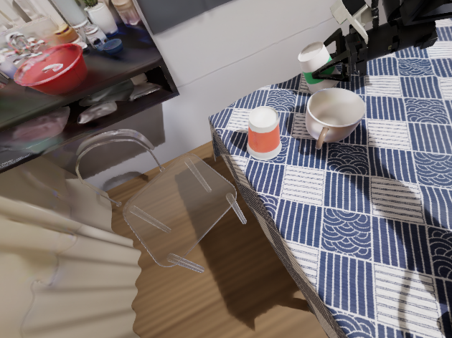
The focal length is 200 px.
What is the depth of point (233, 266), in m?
1.004
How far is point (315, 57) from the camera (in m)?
0.407
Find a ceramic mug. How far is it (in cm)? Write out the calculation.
Position in the image: (333, 104)
Edges: (323, 89), (345, 137)
Span in pixels = √((345 - 323)² + (137 - 89)²) = 53 px
Real span ≈ 11.0 cm
Depth = focal length · real span / span in pixels = 200 · 11.0 / 53 = 41.5 cm
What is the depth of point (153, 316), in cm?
94.3
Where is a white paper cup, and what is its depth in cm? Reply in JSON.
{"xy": [316, 49], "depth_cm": 41.9}
